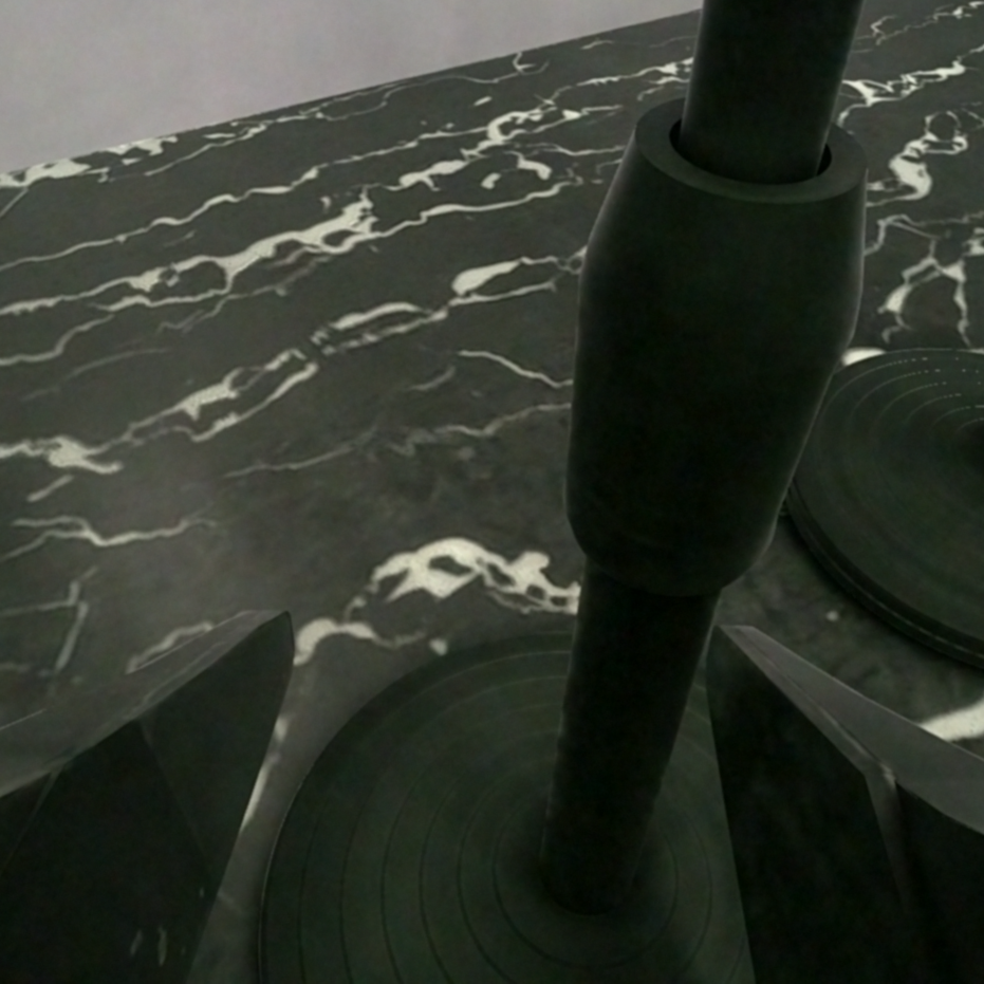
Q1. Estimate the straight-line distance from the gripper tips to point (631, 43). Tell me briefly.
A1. Around 41.0cm to point (631, 43).

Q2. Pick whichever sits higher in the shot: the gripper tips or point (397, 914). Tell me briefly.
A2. In the shot, the gripper tips appear higher than point (397, 914).

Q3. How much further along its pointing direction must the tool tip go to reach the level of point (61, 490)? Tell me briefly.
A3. About 8.4cm, forward only.

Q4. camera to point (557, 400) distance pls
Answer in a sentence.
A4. Point (557, 400) sits about 28.9cm away.

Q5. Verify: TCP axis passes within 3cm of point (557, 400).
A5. nope

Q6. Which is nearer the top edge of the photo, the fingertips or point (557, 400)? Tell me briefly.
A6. Point (557, 400) is closer to the top edge than the fingertips.

